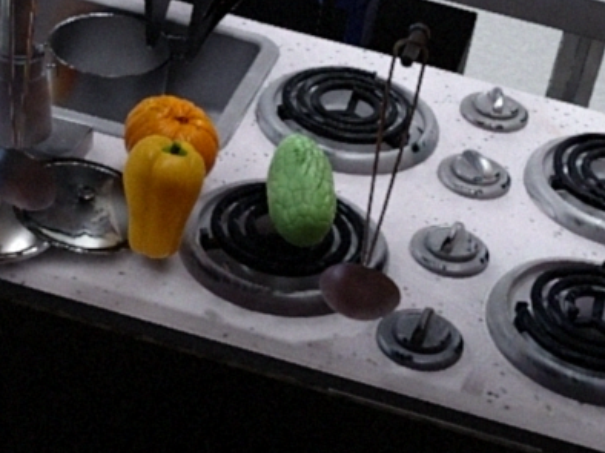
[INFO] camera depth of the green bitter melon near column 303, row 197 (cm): 84
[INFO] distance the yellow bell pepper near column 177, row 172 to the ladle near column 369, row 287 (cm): 14
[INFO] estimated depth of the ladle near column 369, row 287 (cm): 76
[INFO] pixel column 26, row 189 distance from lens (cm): 79
